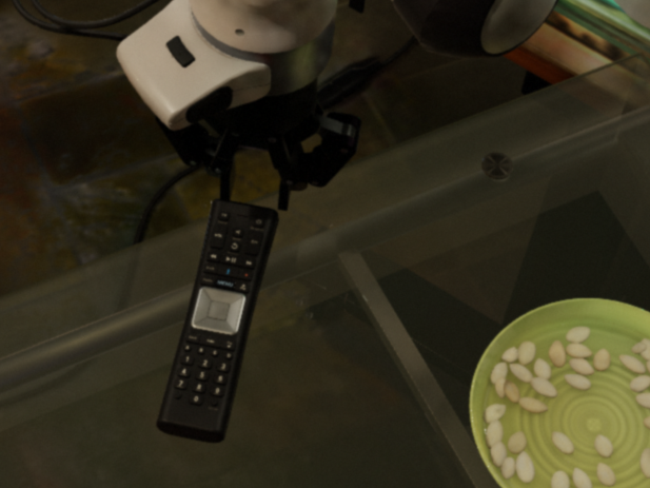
viewer distance to the remote control near (x=224, y=252)	45.5 in
distance from the green plate near (x=610, y=392) to the remote control near (x=224, y=252)	11.7 in
point-to-point distance the spot at (x=627, y=434)–the spot at (x=354, y=73)	45.5 in
the green plate near (x=610, y=392)-the spot at (x=422, y=2) closer to camera	The spot at (x=422, y=2)
depth of the spot at (x=627, y=434)	44.2 in
